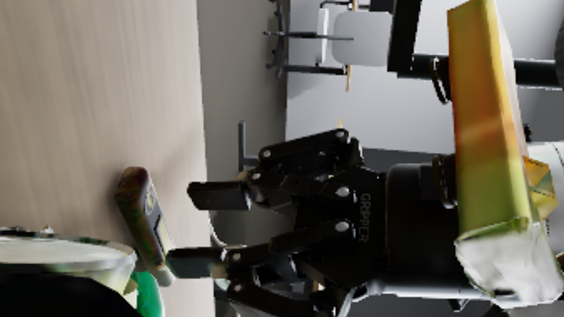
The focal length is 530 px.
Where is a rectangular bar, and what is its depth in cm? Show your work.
Pixel: (139, 222)
Endpoints: (130, 234), (165, 220)
Size in pixels = sqrt((165 - 130)^2 + (234 - 220)^2) = 38 px
Actual size: about 2.3 cm
Depth = focal length * actual size / size in pixels = 530 * 2.3 / 38 = 32.1 cm
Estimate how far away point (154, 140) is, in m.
0.34
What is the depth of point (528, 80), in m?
0.62
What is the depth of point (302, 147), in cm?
32.7
